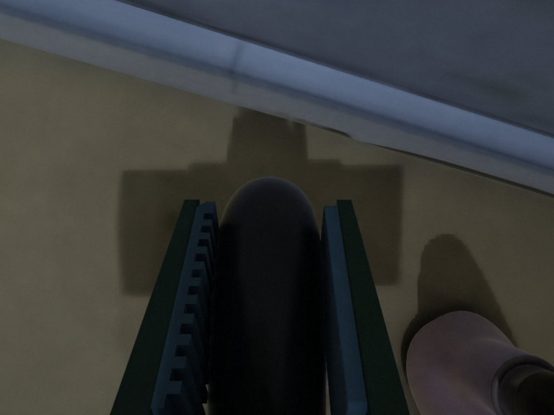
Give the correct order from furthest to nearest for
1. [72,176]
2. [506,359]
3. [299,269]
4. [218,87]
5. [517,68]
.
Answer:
[72,176]
[218,87]
[506,359]
[517,68]
[299,269]

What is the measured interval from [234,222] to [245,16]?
8.0 cm

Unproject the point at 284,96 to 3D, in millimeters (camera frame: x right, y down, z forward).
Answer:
(3, -48, 174)

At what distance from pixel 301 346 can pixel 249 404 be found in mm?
15

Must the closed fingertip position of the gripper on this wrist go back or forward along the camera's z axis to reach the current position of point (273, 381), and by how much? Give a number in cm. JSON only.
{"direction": "back", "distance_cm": 2.5}

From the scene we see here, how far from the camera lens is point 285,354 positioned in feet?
0.256

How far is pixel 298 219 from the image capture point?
0.093m

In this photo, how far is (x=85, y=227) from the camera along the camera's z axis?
235 millimetres

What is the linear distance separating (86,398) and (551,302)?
0.982 feet

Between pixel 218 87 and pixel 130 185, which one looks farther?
pixel 130 185

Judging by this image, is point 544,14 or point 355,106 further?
point 355,106

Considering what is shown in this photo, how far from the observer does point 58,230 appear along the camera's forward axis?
0.234 metres

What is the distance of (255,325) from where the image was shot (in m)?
0.079

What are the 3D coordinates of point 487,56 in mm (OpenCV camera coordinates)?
(60, -43, 113)

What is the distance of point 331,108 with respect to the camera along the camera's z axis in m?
0.173

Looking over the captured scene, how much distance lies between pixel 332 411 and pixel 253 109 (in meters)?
0.186

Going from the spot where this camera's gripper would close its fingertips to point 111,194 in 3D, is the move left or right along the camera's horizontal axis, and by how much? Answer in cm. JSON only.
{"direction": "left", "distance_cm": 9.4}

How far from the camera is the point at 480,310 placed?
256 mm

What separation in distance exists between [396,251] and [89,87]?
20.6 cm

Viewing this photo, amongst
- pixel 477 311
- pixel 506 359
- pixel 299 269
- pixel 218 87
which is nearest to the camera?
pixel 299 269

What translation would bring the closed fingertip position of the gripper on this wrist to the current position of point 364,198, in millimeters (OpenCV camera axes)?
(56, -13, 143)

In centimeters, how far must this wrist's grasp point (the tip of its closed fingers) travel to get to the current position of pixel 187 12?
9.6

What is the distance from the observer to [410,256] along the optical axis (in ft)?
0.820

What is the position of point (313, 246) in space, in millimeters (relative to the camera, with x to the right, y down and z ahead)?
(8, 9, 91)

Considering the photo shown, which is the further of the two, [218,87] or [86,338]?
[86,338]

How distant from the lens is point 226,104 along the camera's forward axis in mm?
234
